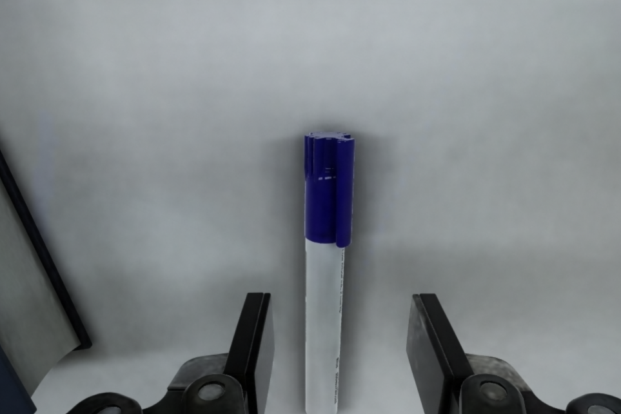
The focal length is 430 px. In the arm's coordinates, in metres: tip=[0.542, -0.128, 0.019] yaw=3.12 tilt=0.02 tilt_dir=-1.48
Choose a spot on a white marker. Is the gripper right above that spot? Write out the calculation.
White marker: pixel (318, 309)
Where the gripper would land: (338, 271)
Offset right in the picture ≈ -0.008 m
Offset up in the picture ≈ -0.016 m
Picture right, in the arm's axes = (cos(yaw), sin(yaw)) = (cos(3.12), sin(3.12)) = (-1.000, 0.022)
Picture up, in the arm's axes = (-sin(yaw), cos(yaw)) = (-0.022, -1.000)
Move = offset right * picture right + offset up * picture up = -0.008 * (-1.000, 0.022) + (-0.016) * (-0.022, -1.000) = (0.008, 0.016) m
Goal = tip + move = (0.542, -0.128) + (0.008, 0.016) = (0.550, -0.112) m
Length of the move = sqrt(0.008^2 + 0.016^2) = 0.018 m
Lined up (within 0.02 m)? 0.018 < 0.02, so yes
